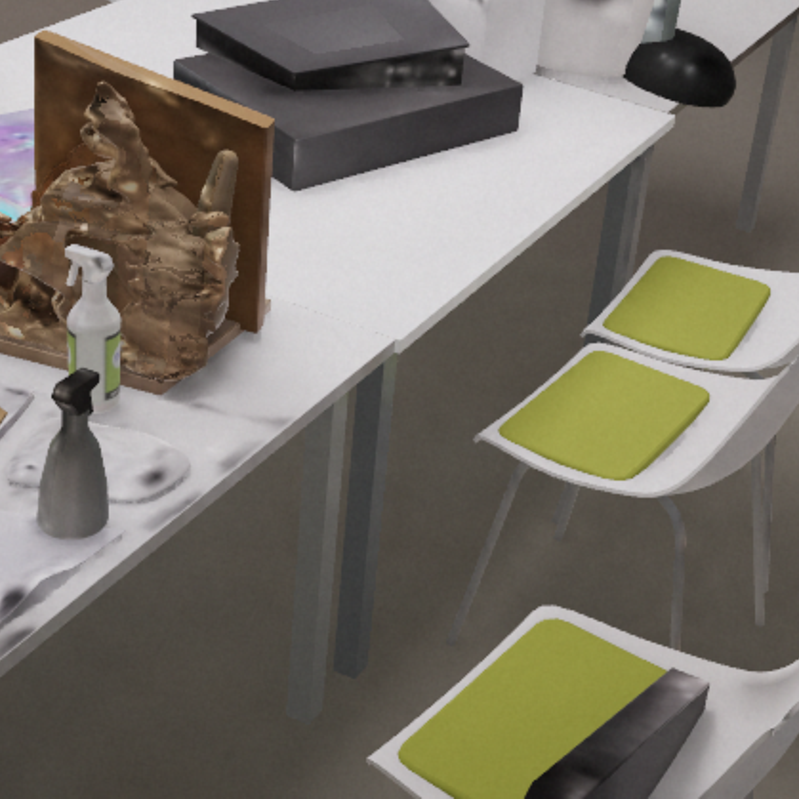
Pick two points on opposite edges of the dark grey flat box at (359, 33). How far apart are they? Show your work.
Actual size: about 48.9 cm
Edge pixels: (196, 40), (455, 29)
Size in the image = sqrt((455 - 196)^2 + (40 - 29)^2) = 259 px
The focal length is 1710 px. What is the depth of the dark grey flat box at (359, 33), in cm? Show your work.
Depth = focal length * actual size / size in the image = 1710 * 48.9 / 259 = 322.9 cm
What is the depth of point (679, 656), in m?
2.460
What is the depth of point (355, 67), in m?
3.182
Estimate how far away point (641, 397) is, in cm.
308.9
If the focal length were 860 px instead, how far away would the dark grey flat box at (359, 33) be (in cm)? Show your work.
Depth = focal length * actual size / size in the image = 860 * 48.9 / 259 = 162.4 cm
